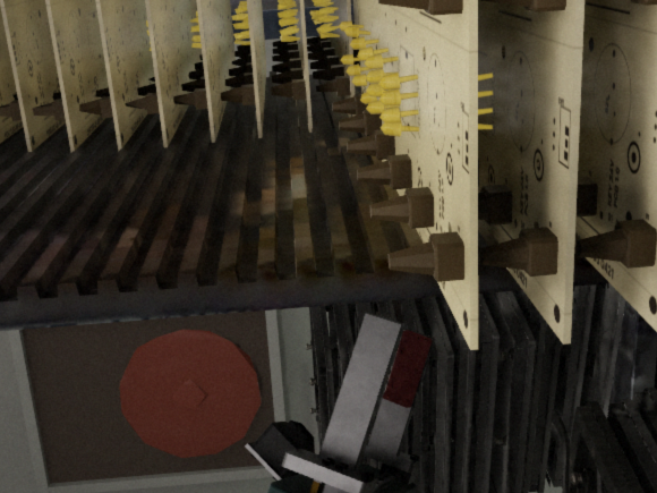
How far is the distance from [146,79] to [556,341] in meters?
0.499

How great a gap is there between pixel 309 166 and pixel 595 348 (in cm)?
56.4

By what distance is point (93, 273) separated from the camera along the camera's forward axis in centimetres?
22.8

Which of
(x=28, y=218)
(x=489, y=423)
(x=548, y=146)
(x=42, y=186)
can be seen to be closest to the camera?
(x=548, y=146)

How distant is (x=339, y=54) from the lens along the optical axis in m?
0.432

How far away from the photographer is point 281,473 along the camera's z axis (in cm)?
42.0

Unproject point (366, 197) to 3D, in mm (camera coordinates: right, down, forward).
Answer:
(12, -15, 266)

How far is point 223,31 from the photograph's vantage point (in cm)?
46.6

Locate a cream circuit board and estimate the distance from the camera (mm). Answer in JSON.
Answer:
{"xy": [407, 87], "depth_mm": 231}

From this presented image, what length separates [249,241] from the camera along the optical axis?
24.4 centimetres

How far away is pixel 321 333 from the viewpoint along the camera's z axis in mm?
796

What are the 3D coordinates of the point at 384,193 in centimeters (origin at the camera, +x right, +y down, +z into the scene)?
(1.8, -1.7, 27.6)

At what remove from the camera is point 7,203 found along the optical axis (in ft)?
0.936

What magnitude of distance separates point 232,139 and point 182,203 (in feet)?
0.339

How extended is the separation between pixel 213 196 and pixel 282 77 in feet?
0.454

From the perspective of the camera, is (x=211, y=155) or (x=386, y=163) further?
(x=211, y=155)

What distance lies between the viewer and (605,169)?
199 millimetres

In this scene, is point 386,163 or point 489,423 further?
point 489,423
